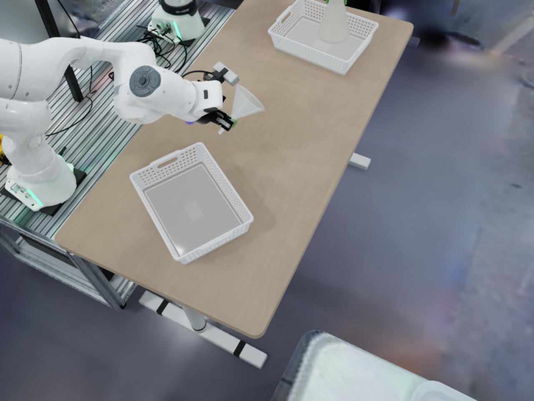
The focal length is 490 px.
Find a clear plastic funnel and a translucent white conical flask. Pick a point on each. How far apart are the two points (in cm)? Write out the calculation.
Clear plastic funnel: pixel (248, 102), depth ~ 129.5 cm
Translucent white conical flask: pixel (339, 26), depth ~ 148.2 cm
Gap across the image ~ 37.5 cm
Depth gap = 148.2 - 129.5 = 18.7 cm
Straight-line distance = sqrt(gap across the image**2 + depth gap**2) = sqrt(37.5**2 + 18.7**2) = 41.9 cm
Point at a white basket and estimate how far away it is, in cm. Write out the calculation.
Location: (193, 190)
Edges: (153, 222), (229, 181)
Apparent size = sqrt((229 - 153)**2 + (222 - 181)**2) = 86 px
True size ~ 21.8 cm
Distance = focal length * true size / apparent size = 490 * 21.8 / 86 = 124.2 cm
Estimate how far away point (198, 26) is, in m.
1.887
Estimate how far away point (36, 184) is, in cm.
142.2
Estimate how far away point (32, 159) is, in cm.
134.5
